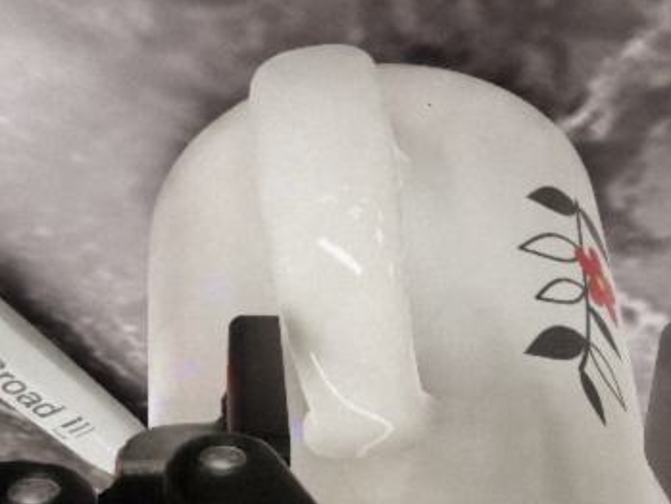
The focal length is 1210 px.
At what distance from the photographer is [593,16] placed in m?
0.241

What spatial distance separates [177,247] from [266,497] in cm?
12.7

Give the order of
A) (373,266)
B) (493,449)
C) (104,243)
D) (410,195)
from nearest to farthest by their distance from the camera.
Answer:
(373,266) < (493,449) < (410,195) < (104,243)

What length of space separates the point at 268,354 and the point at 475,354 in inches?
2.15

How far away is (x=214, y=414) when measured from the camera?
7.93 inches

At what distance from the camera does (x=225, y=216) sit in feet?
0.743

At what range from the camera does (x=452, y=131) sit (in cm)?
22.9

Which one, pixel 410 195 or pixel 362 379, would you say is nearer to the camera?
pixel 362 379

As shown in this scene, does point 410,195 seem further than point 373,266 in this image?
Yes

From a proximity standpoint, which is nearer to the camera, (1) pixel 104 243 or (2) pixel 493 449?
(2) pixel 493 449

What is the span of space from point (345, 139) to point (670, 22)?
0.108m

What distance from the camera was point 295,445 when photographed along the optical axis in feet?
0.615

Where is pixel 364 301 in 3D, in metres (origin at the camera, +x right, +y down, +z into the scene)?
(0.004, 0.007, 0.162)

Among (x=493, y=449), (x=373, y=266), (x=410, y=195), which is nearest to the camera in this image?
(x=373, y=266)

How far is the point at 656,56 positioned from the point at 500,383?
92mm

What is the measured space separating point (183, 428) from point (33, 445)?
21.2cm

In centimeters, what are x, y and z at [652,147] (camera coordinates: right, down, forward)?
(7.0, -2.3, 26.7)

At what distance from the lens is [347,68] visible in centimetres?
17.1

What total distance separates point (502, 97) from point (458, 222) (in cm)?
4.1

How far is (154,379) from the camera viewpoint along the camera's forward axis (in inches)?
8.99

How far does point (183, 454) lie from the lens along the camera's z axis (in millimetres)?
120

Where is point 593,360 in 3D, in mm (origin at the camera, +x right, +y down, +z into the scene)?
(44, 19, 208)

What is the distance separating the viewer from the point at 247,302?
210mm
